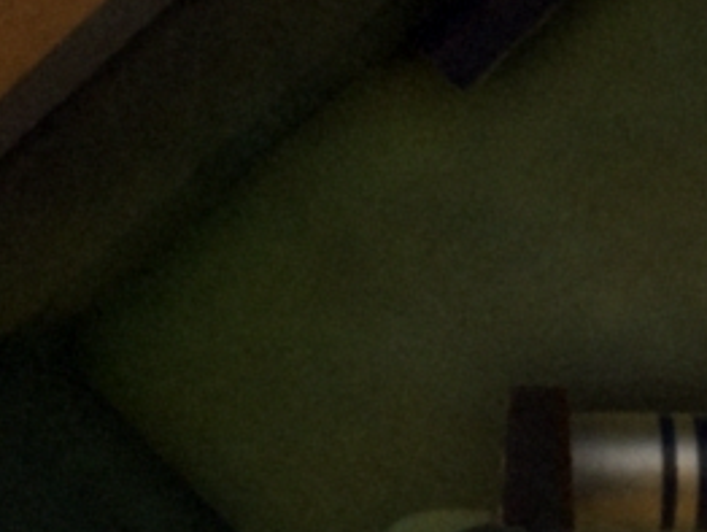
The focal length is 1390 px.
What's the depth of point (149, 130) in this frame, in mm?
around 145 mm
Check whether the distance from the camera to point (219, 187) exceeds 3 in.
yes
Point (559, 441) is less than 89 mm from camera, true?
no
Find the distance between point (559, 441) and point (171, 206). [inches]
around 2.2 in
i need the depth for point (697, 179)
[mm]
around 168 mm
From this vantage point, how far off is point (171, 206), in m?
around 0.170 m
